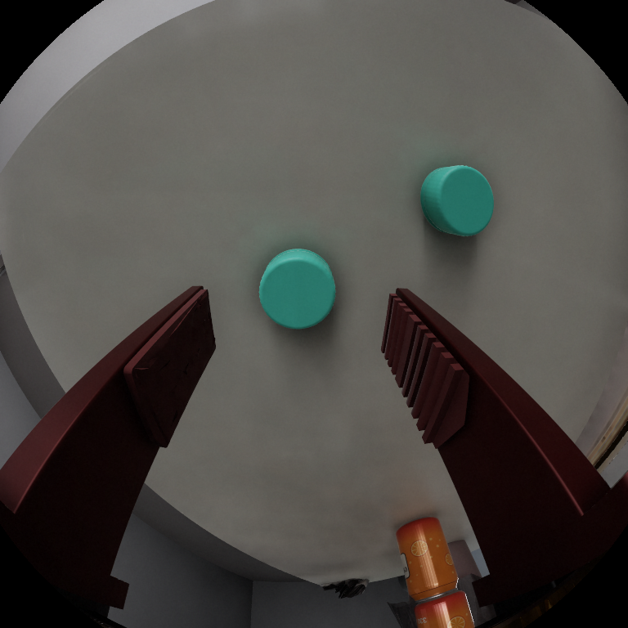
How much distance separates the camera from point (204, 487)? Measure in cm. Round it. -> Somewhere near 20 cm.
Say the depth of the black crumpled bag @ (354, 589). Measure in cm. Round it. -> 43 cm or so.
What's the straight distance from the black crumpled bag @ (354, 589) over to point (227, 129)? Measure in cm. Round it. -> Approximately 94 cm.
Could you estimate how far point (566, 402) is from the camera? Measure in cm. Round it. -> 18 cm from the camera.
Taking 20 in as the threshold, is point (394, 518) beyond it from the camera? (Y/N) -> N
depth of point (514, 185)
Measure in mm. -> Maybe 101 mm.
